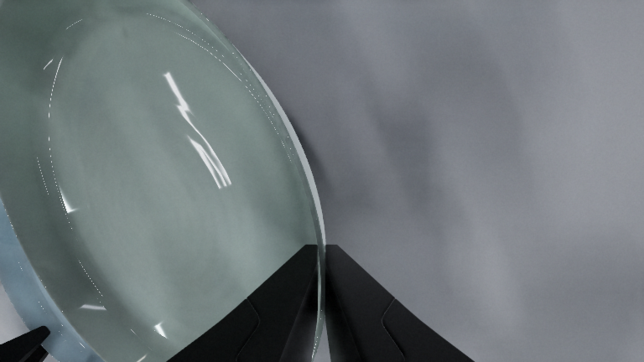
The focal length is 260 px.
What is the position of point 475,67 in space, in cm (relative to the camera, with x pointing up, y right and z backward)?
(3.9, 5.3, -8.9)

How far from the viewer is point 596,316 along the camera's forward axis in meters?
0.094

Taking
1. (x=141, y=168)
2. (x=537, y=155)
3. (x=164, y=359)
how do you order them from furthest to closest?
1. (x=164, y=359)
2. (x=141, y=168)
3. (x=537, y=155)

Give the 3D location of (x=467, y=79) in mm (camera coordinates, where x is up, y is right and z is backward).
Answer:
(36, 51, -90)

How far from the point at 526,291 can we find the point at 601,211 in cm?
3.9

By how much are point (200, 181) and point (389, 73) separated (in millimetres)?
86

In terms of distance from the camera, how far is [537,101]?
8.5 cm

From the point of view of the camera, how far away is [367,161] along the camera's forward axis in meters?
0.111

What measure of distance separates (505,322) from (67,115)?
0.221 meters

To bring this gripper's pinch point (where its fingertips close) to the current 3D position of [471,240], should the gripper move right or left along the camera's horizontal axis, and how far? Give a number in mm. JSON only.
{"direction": "right", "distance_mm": 61}

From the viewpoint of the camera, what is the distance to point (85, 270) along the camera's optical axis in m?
0.154

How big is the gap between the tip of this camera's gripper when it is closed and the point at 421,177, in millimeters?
54

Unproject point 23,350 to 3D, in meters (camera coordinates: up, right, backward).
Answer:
(-0.165, -0.289, -0.249)

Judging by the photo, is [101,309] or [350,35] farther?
[101,309]

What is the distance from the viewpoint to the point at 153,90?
0.328ft

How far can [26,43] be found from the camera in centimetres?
10.7

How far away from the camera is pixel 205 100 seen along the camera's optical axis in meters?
0.092

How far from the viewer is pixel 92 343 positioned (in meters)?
0.140

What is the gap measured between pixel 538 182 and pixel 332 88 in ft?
0.276

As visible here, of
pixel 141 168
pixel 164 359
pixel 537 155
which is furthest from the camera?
pixel 164 359

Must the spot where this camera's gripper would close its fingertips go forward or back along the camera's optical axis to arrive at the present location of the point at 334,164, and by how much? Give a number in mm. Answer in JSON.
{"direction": "forward", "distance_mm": 34}

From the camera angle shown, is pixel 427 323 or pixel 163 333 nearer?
pixel 427 323

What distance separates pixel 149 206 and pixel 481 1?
0.505 ft

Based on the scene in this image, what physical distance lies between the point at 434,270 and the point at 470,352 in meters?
0.042

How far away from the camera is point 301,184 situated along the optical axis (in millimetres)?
85

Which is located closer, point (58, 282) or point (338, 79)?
point (338, 79)

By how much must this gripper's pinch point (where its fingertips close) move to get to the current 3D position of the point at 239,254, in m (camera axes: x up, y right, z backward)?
(-0.004, -0.033, -0.021)
